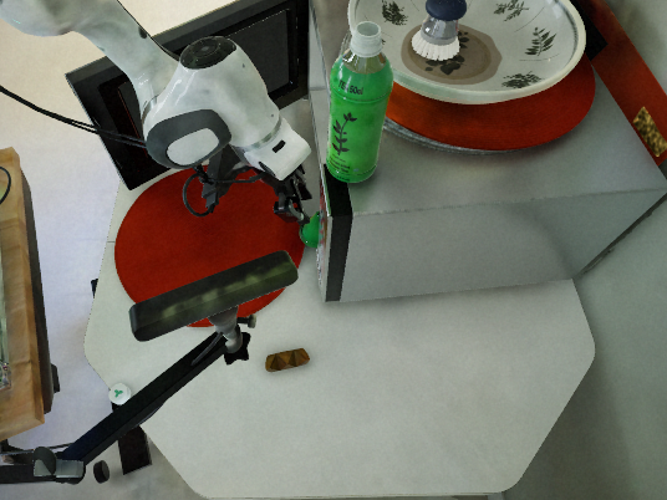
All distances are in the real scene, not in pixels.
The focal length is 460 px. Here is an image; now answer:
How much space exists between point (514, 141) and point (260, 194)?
513mm

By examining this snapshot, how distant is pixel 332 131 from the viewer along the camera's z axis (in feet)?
1.757

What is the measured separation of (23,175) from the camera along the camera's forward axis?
99.5cm

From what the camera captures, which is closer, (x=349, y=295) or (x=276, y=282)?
(x=276, y=282)

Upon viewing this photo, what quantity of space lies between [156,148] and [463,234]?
1.426 feet

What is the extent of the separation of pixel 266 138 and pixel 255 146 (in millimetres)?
19

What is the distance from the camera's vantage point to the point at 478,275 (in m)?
0.789

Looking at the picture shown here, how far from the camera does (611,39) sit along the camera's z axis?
76.6 cm

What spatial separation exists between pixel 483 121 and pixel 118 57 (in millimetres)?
503

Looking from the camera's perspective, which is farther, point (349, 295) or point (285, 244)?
point (285, 244)

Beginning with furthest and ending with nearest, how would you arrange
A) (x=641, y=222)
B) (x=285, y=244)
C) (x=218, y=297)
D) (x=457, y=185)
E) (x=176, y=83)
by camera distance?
1. (x=285, y=244)
2. (x=641, y=222)
3. (x=457, y=185)
4. (x=176, y=83)
5. (x=218, y=297)

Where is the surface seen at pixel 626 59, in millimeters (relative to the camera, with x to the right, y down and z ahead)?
(454, -297, 734)

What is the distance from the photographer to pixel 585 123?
0.679 meters

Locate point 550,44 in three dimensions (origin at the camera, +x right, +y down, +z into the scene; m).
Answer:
(0.320, -0.305, 0.692)

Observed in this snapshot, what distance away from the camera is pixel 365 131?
51.7 centimetres

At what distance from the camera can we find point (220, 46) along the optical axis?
0.550 m

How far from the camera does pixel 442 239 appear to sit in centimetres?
66.3

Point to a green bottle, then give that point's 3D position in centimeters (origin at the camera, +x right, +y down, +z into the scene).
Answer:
[349, 78], at (1.5, -17.4, 46.5)
